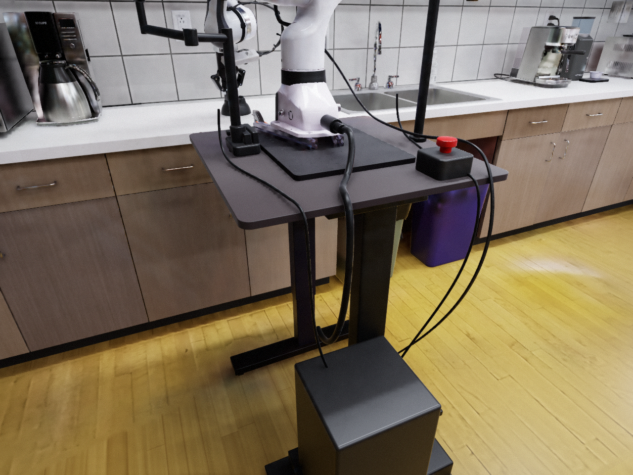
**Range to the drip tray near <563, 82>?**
Approx. 2.21 m

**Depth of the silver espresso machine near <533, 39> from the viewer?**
Approx. 2.25 m

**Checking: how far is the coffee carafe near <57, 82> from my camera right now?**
Approx. 1.39 m

